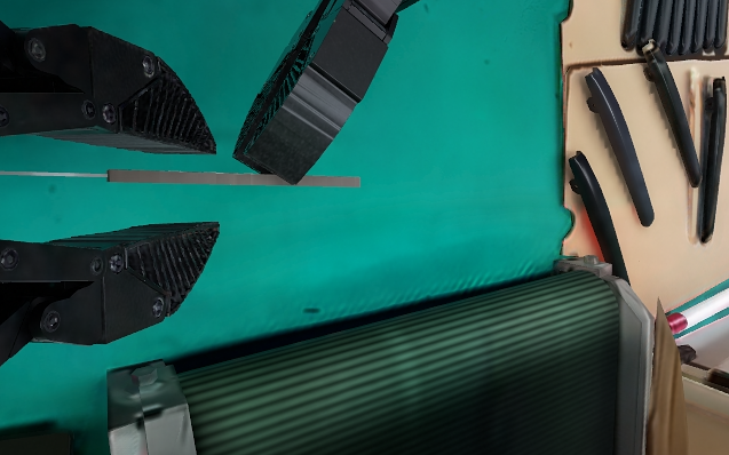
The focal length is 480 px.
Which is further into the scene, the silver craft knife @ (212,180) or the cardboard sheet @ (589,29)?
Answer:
The cardboard sheet.
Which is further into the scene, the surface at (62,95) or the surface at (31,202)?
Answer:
The surface at (31,202).
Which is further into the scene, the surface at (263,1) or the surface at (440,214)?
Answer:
The surface at (440,214).
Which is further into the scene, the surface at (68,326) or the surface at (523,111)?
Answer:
The surface at (523,111).
